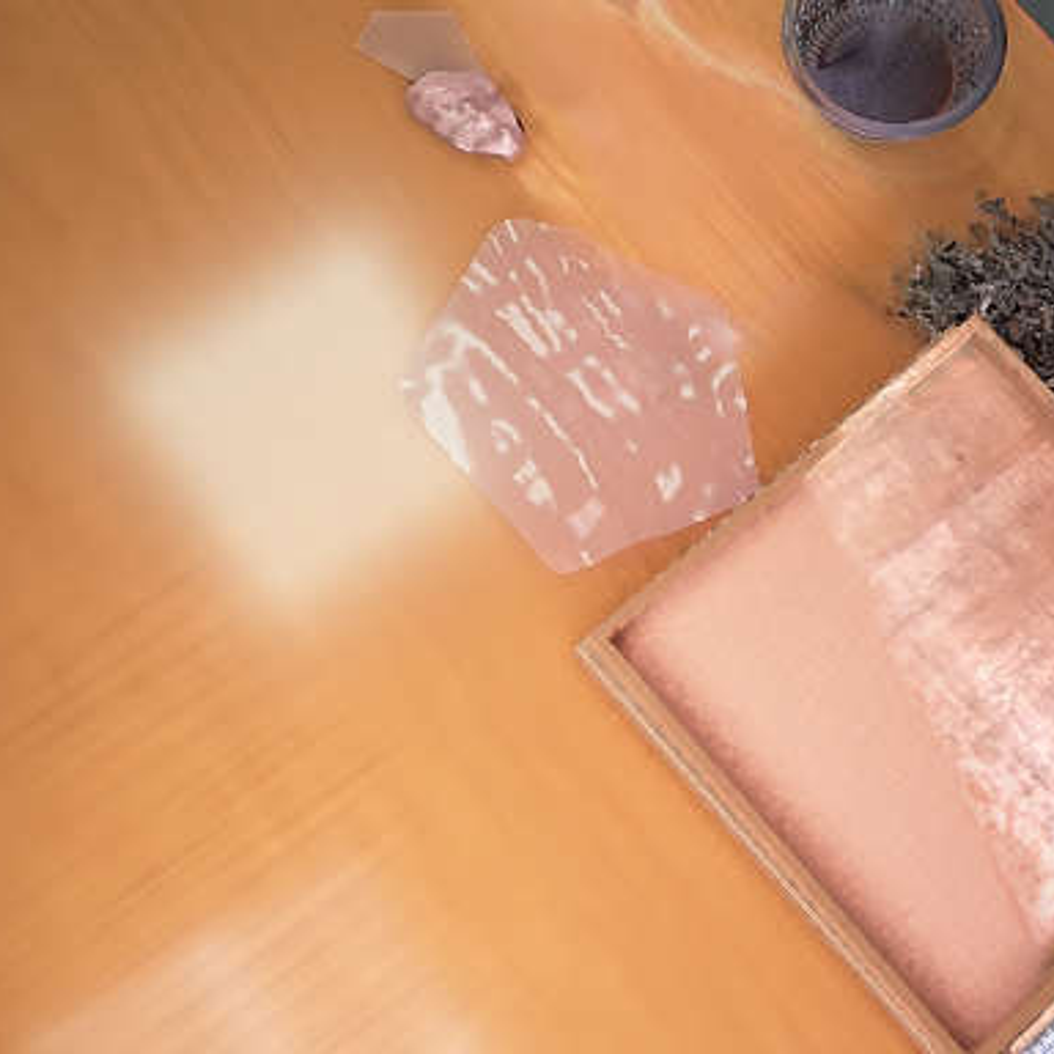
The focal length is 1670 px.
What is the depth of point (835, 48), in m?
1.426
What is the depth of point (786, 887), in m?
1.207
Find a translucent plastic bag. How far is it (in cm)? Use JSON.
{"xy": [660, 437], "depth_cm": 132.3}
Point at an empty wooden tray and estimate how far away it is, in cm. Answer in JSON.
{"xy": [1011, 654], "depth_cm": 122.9}
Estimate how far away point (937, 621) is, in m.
1.235
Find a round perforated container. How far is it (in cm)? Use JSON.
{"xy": [898, 97], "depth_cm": 141.5}
